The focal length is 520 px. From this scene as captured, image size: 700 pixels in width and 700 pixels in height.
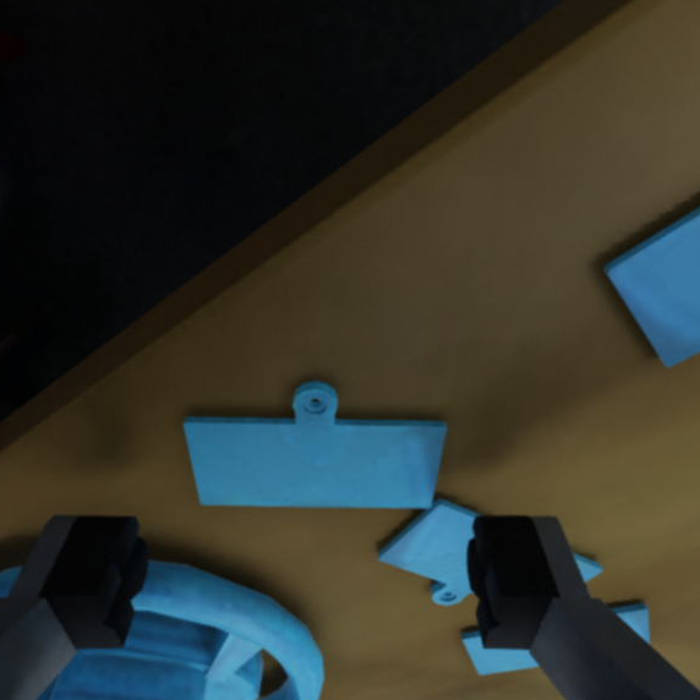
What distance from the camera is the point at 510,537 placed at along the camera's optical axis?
0.306 ft

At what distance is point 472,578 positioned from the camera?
102 mm

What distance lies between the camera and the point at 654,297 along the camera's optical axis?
0.087 metres

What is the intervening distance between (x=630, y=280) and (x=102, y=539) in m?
0.100

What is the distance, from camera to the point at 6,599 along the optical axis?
0.083 metres

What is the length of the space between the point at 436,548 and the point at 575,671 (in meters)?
0.047

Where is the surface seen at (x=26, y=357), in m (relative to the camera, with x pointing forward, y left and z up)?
(0.912, 0.570, -0.015)

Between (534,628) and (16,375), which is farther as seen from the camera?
(16,375)

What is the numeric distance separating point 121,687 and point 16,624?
2.42 inches

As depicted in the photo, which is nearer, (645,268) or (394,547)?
(645,268)

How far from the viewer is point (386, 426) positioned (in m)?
0.104

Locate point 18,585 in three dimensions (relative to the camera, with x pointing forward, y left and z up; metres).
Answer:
(0.084, 0.054, -0.038)

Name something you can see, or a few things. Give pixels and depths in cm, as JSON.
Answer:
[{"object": "light blue cover plate", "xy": [275, 472], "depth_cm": 11.2}]

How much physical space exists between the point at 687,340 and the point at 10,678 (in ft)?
0.408

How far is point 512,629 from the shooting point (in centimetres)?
9.1

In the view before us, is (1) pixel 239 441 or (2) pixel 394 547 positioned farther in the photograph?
(2) pixel 394 547

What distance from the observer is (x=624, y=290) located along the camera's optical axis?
0.086 meters

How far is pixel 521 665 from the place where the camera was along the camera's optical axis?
0.167 meters
